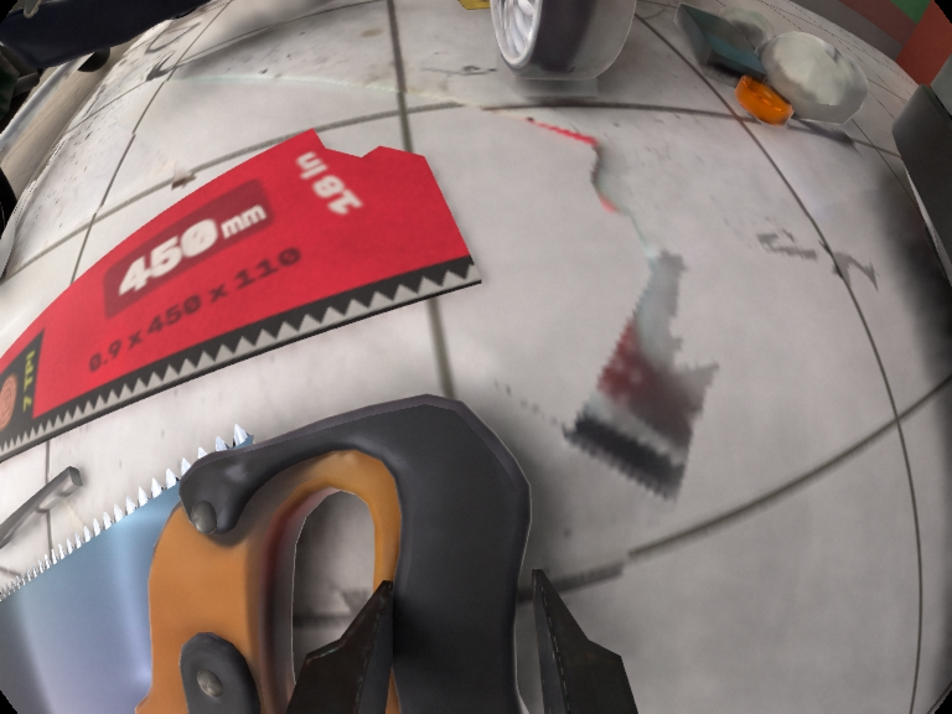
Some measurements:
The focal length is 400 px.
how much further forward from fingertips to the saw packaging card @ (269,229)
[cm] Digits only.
7.5

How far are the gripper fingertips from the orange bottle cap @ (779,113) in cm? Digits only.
29.7

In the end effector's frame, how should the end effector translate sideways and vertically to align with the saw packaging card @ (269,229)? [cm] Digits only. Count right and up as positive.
[-8.0, 8.9]

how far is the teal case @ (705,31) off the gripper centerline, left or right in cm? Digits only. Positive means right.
17.2

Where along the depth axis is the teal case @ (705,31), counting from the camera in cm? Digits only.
19.1

